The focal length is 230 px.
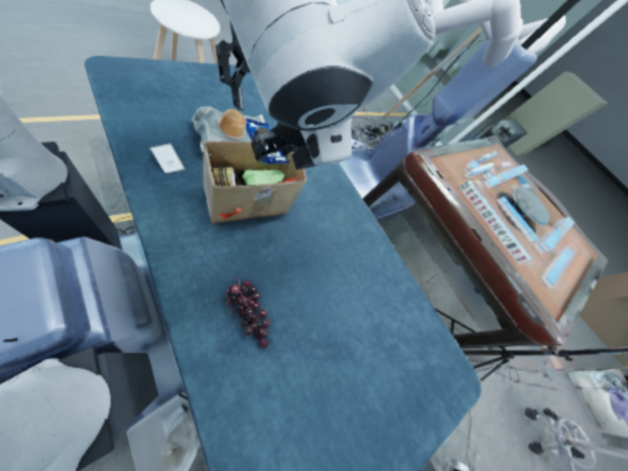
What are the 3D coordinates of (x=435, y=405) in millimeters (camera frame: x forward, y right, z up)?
(645, 308, -448)

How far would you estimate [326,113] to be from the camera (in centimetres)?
23.4

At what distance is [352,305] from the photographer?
0.668m

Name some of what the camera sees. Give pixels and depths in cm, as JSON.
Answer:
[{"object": "orange jelly cup", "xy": [230, 121], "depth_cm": 64.4}, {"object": "white rectangular block", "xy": [170, 160], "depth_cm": 60.5}, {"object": "dark red grapes", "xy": [258, 331], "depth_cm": 51.1}]

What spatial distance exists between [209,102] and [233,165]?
358mm

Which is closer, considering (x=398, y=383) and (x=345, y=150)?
(x=345, y=150)

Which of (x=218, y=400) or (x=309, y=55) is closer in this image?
(x=309, y=55)

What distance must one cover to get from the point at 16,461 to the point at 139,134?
0.695 meters

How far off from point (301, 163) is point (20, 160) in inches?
21.19

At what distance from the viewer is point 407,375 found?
0.646 meters

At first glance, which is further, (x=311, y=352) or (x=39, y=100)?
(x=39, y=100)

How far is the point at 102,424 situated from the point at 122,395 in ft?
0.266

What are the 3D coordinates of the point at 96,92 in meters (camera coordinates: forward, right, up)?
(0.606, -0.645, 0.419)

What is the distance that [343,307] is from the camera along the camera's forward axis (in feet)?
2.142

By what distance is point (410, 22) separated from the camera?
0.665ft

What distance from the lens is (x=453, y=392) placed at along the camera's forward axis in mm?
686

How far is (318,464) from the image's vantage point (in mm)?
473

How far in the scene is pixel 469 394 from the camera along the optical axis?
70.6 centimetres
